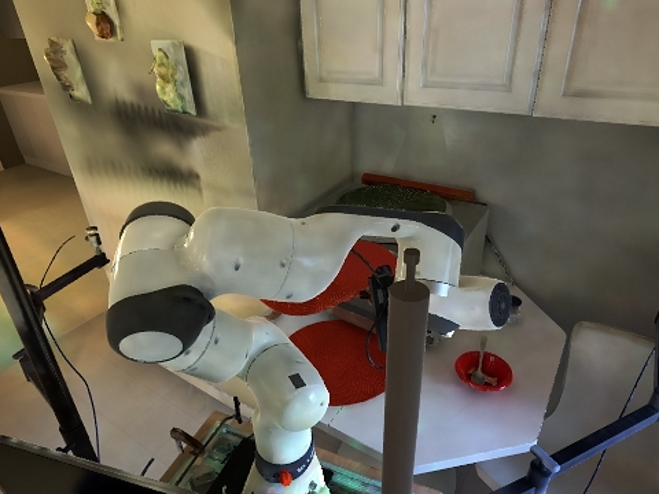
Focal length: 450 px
please estimate depth for the reddish brown serving tray near (x=368, y=177)
Use centimeters. Answer in a sentence.

The reddish brown serving tray near (x=368, y=177) sits about 178 centimeters away.

Could you check which is nearer to the camera, the spot at pixel (x=346, y=266) or the spot at pixel (x=416, y=356)? Answer in a sentence.

Pretty sure it's the spot at pixel (x=416, y=356).

Taking depth into account, what's the distance between the spot at pixel (x=76, y=146) and the reddish brown serving tray near (x=368, y=177)? Use centimeters. Tell me briefly.

roughly 126 centimeters

Which one is less deep in the scene, the red bowl near (x=463, y=362) or the spot at pixel (x=632, y=420)? Answer in a sentence.

The closer one is the spot at pixel (x=632, y=420).

I'd like to know how much farther the spot at pixel (x=133, y=378) is than the spot at pixel (x=76, y=146) from where the camera is. Use centimeters. Tell me briefly.

Just about 42 centimeters.

